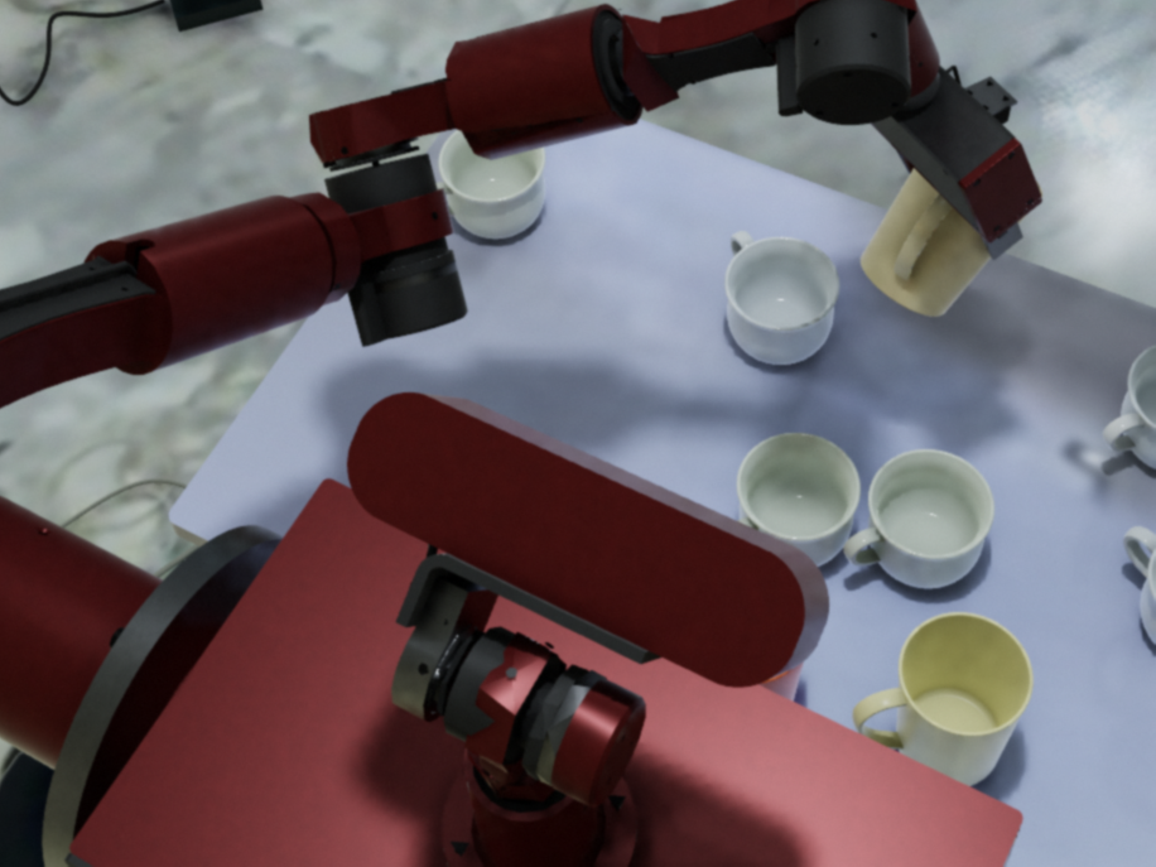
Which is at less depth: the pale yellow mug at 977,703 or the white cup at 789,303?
The pale yellow mug.
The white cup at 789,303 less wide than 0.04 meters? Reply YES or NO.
NO.
